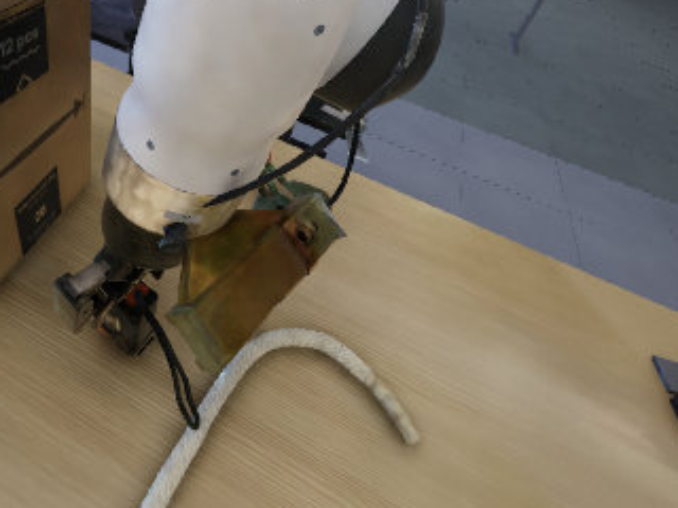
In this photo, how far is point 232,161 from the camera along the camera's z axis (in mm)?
208

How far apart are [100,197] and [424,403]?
417mm

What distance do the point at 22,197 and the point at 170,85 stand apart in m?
0.31

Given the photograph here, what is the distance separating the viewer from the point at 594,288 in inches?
28.06

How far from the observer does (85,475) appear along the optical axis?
35.3cm

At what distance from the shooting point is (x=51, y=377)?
37.8 cm

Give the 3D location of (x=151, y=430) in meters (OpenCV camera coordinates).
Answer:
(-0.160, 0.141, 0.389)

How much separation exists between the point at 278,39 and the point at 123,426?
355mm

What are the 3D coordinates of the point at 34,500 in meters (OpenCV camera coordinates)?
(-0.223, 0.173, 0.332)

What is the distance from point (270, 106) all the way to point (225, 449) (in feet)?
1.06

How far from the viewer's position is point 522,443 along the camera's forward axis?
0.52 metres

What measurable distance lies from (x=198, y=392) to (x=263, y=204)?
0.25 m

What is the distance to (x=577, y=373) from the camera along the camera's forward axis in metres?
0.60

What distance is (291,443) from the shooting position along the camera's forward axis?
43.0 centimetres

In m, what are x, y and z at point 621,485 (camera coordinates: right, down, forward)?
(0.242, 0.195, 0.533)

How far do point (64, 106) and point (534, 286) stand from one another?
611 millimetres

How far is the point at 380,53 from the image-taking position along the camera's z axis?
0.811ft

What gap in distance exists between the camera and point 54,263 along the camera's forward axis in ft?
1.43
